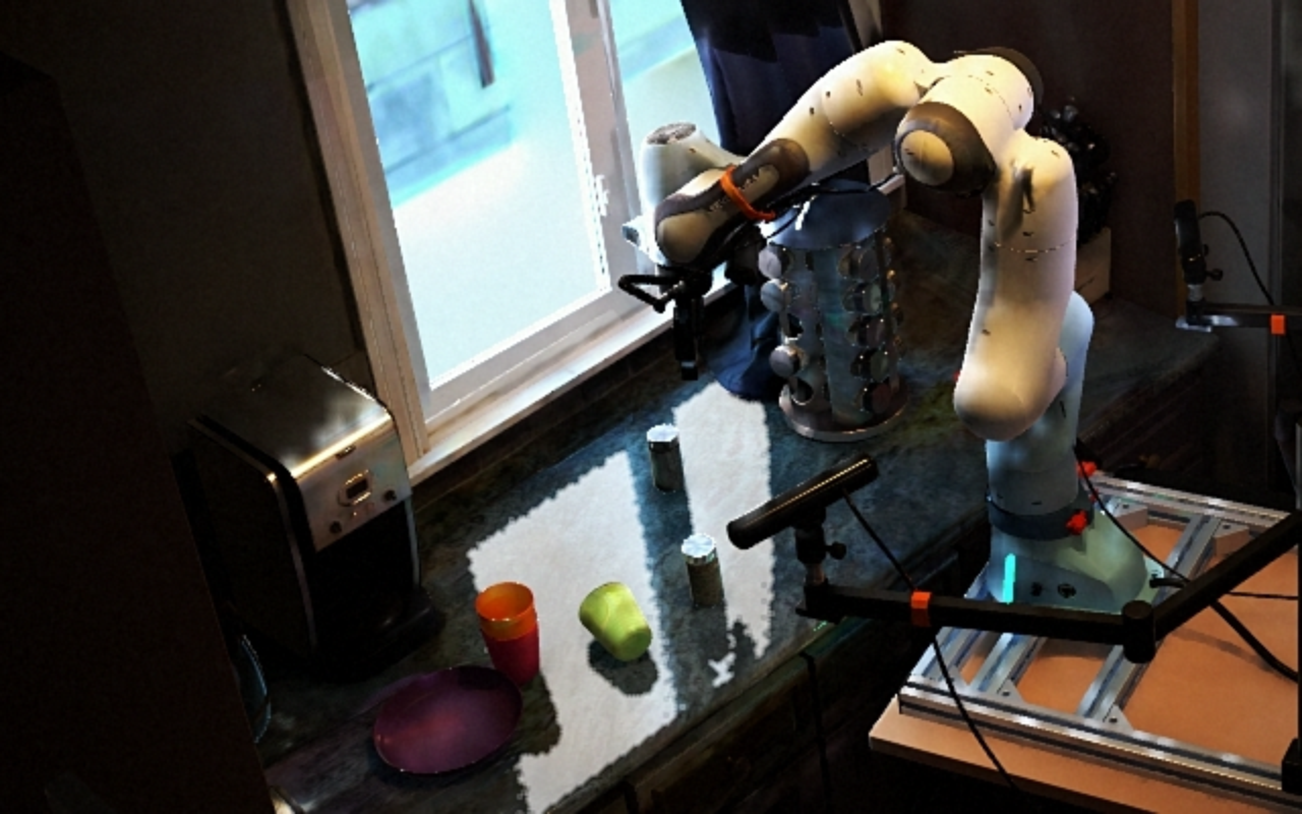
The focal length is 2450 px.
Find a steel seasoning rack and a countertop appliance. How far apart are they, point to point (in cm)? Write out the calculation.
Steel seasoning rack: pixel (822, 424), depth ≈ 352.0 cm
Countertop appliance: pixel (308, 507), depth ≈ 306.3 cm
Gap across the image ≈ 68.4 cm
Depth gap = 352.0 - 306.3 = 45.7 cm
Straight-line distance = √(gap across the image² + depth gap²) = √(68.4² + 45.7²) = 82.3 cm
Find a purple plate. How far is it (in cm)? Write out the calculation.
Location: (436, 721)
Edges: (380, 756), (518, 688)
Size in the image = √((518 - 380)² + (756 - 688)²) = 154 px
Actual size ≈ 19.7 cm
Distance from the camera = focal length · actual size / size in the image = 2450 · 19.7 / 154 = 313.4 cm
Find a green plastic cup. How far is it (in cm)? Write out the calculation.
Location: (629, 633)
Edges: (592, 592), (648, 649)
Size in the image = √((648 - 592)² + (649 - 592)²) = 80 px
Actual size ≈ 10.5 cm
Distance from the camera = focal length · actual size / size in the image = 2450 · 10.5 / 80 = 321.6 cm
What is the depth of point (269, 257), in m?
3.198
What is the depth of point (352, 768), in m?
3.091
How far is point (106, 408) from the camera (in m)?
1.952
